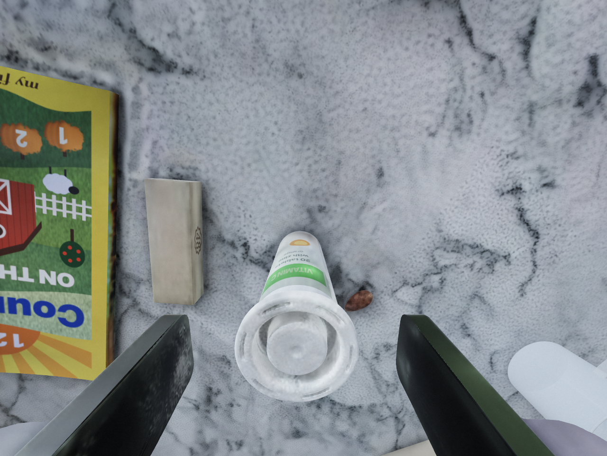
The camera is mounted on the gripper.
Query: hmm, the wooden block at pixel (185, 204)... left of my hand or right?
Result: left
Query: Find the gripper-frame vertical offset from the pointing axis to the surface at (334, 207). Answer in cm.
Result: 3.0 cm up
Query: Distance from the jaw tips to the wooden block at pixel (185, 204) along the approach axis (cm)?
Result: approx. 5.9 cm
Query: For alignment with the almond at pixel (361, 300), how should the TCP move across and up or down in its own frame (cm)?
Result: 4.0 cm right / 3.0 cm down
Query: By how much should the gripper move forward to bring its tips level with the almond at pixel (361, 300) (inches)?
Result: approx. 2.6 in
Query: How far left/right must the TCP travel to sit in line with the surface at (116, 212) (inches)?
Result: 4.5 in left
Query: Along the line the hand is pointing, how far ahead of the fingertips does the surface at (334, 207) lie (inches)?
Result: approx. 2.9 in
